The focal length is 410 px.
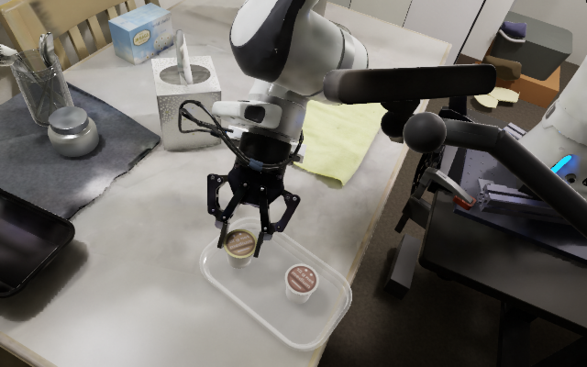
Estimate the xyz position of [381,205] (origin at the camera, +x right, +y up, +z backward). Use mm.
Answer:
(165, -42, -775)

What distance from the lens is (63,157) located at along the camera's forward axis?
74.2cm

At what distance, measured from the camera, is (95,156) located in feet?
2.471

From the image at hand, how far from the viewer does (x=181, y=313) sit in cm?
59.1

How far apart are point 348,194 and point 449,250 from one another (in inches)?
8.25

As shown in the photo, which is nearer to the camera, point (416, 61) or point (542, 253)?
point (542, 253)

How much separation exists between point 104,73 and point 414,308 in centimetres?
123.4

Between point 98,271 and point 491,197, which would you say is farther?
point 491,197

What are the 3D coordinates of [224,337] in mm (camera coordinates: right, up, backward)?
(-97, -215, -577)

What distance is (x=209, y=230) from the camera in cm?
68.9

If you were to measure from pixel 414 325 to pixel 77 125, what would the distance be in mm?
1228

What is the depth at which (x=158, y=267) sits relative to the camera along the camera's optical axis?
633mm

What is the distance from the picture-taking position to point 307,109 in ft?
3.044

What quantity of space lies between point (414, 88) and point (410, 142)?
5.3 centimetres

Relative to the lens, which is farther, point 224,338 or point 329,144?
point 329,144

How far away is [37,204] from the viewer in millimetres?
671

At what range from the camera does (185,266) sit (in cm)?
64.0

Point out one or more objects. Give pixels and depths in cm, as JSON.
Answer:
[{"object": "spoon", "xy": [47, 55], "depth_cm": 70.8}, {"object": "cup", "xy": [234, 242], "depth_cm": 60.5}, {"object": "small jar", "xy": [75, 141], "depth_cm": 71.8}, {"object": "white tissue", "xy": [180, 35], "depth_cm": 71.2}]
